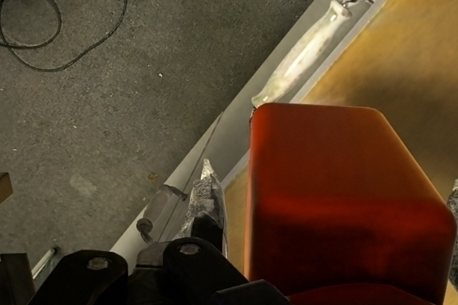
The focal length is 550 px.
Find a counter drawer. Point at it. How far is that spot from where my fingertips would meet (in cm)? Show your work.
Where the fingertips would meet: pixel (328, 211), depth ≈ 17.2 cm
Counter drawer: pixel (294, 59), depth ≈ 40.5 cm
Forward = object depth − fingertip depth = 40.5 − 17.2 = 23.3 cm
Right of the fingertips ≈ 1.2 cm
Down from the fingertips ≈ -7.6 cm
Straight-line distance = √(forward² + right² + down²) = √(23.3² + 1.2² + (-7.6)²) = 24.5 cm
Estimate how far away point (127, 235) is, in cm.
115.0
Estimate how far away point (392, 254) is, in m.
0.146
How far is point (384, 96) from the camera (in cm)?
32.6
